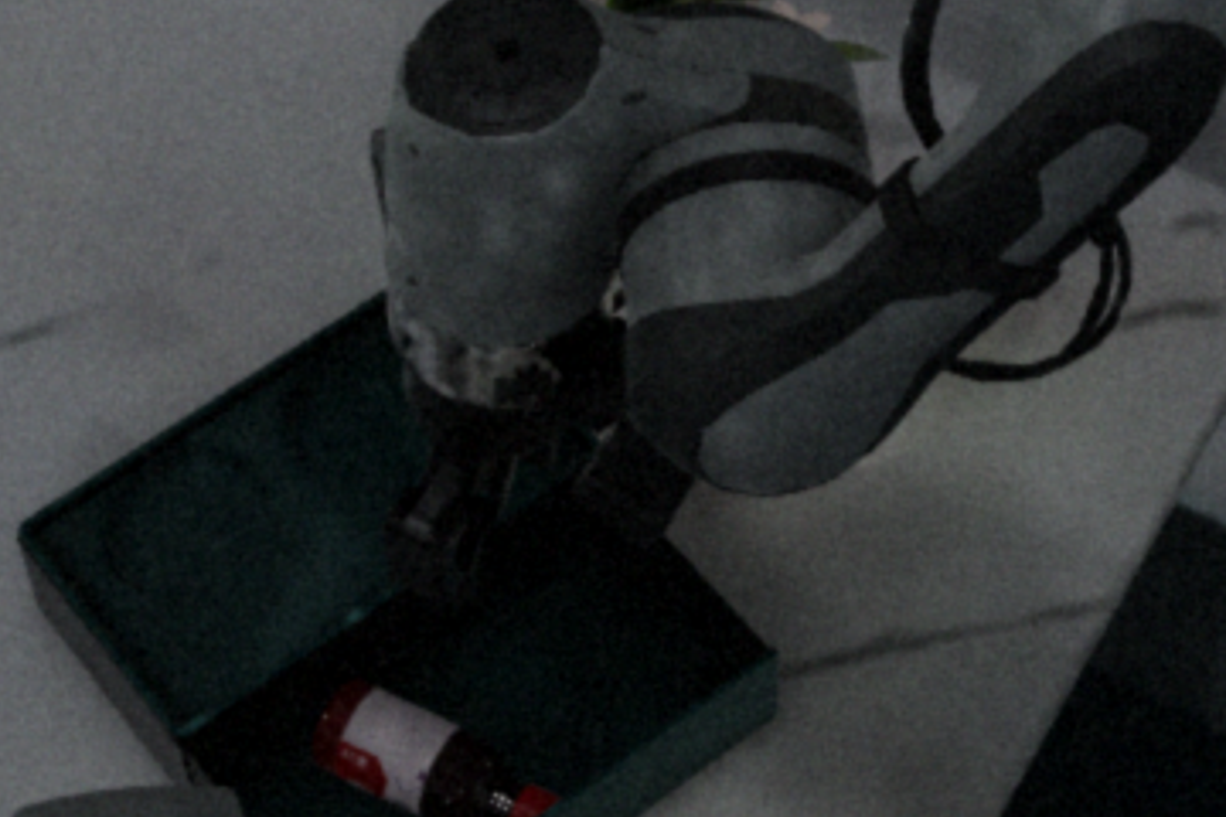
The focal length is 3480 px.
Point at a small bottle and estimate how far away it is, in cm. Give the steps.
Pixel: (444, 781)
Endpoints: (323, 714), (513, 809)
Size in pixels = sqrt((513 - 323)^2 + (809 - 714)^2) = 212 px
Real size ≈ 9.6 cm
Depth = focal length * real size / size in pixels = 3480 * 9.6 / 212 = 157.6 cm
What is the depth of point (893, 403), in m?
1.210
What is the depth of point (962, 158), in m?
1.145
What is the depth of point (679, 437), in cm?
121.5
